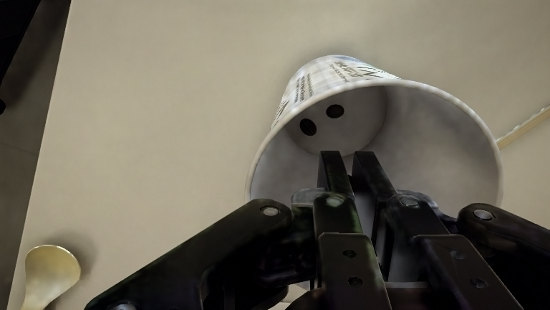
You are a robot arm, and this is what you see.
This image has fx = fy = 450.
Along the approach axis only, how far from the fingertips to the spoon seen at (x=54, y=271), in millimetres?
91
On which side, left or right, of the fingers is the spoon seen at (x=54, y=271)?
left
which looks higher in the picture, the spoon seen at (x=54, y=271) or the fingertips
The fingertips
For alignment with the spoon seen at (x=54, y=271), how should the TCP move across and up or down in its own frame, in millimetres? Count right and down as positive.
(-172, 116)
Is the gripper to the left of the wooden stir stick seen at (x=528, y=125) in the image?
Yep
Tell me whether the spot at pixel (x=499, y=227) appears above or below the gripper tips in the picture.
Below
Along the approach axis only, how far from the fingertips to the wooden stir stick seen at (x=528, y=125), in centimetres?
9.2
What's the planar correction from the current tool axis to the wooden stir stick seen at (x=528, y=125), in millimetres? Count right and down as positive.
(122, 14)
